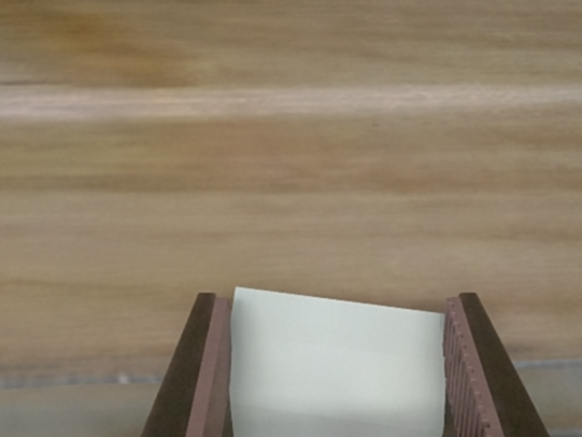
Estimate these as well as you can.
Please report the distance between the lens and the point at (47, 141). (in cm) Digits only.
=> 24.6
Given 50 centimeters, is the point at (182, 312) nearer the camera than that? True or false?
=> True
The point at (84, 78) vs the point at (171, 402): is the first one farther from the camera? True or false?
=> True
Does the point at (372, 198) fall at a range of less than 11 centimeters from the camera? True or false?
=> False
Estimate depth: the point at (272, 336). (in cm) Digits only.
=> 18.8
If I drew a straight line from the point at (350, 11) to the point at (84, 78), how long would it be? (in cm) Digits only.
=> 9.1
